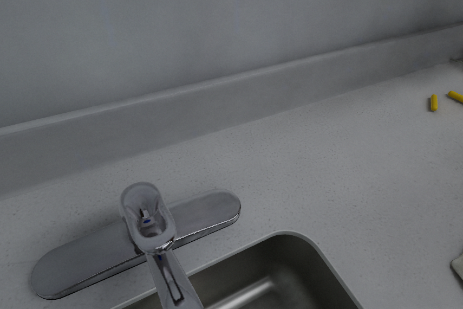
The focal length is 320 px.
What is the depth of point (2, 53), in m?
0.331
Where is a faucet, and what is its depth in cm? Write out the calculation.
Pixel: (107, 251)
Edge pixels: (74, 239), (94, 284)
Apparent size = sqrt((94 - 74)^2 + (284 - 239)^2) = 49 px
Real size ≈ 5.8 cm
Distance from the camera = focal length * real size / apparent size = 320 * 5.8 / 49 = 37.9 cm
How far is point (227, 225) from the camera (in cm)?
41.7
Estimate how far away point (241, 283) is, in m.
0.497
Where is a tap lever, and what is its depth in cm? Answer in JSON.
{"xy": [135, 205], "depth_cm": 31.1}
